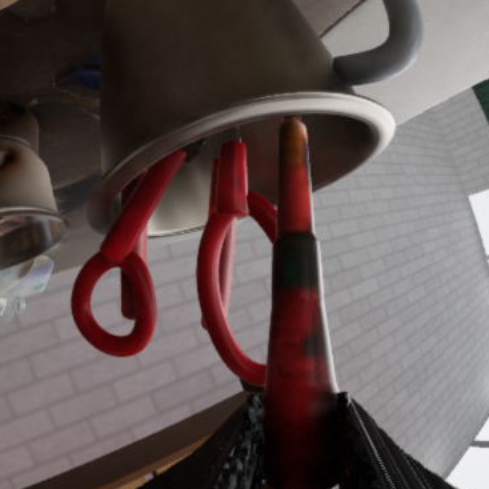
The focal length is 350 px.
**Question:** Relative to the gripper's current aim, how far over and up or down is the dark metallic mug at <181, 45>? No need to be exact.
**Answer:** It needs 4 centimetres to the left and 11 centimetres up.

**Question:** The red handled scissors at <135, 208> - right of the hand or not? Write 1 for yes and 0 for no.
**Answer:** 0

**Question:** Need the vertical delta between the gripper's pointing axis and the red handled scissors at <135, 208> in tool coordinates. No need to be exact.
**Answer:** About 5 centimetres up.

